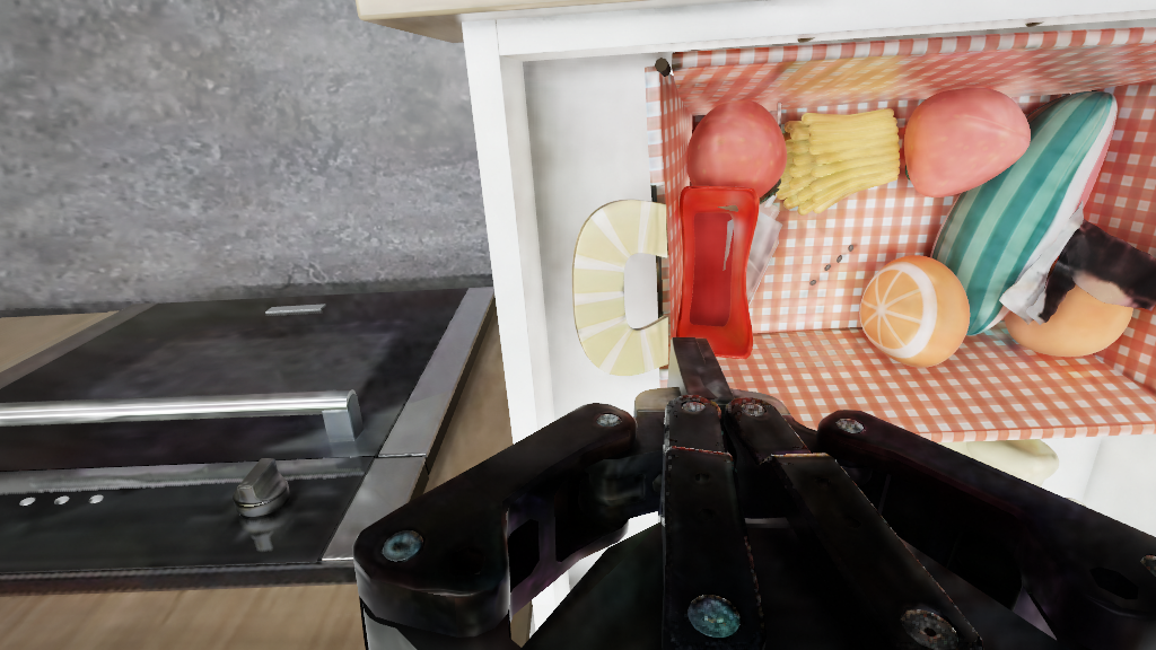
1. In this image, which is closer: the oven door at column 222, row 371 or the yellow toy fries at column 824, row 142?
1: the yellow toy fries 2: the oven door
1
2. Let's figure out how wide the orange plushie at column 904, row 304 is.
1: 27 mm 2: 56 mm
2
3. Let me know the depth of the orange plushie at column 904, row 304.
1: 152 mm 2: 314 mm
2
